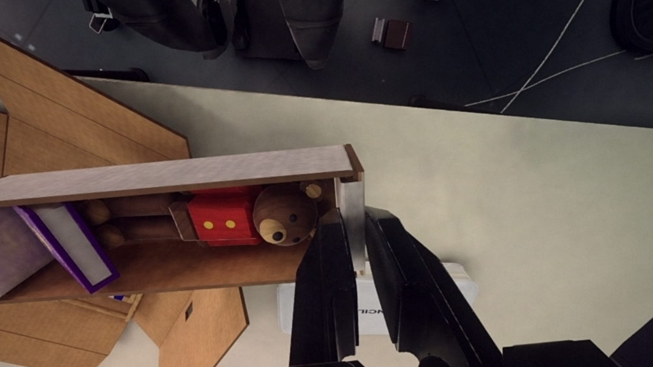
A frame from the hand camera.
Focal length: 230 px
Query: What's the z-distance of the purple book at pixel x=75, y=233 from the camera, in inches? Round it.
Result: Around 4 inches.
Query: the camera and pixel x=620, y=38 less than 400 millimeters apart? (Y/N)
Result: N.
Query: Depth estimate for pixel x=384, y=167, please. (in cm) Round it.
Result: It's roughly 20 centimeters from the lens.
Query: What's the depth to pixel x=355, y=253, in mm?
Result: I'd say 95 millimeters.
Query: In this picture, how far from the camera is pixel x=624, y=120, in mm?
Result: That's 1048 millimeters.
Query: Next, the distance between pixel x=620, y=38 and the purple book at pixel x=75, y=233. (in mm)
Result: My estimate is 1556 millimeters.
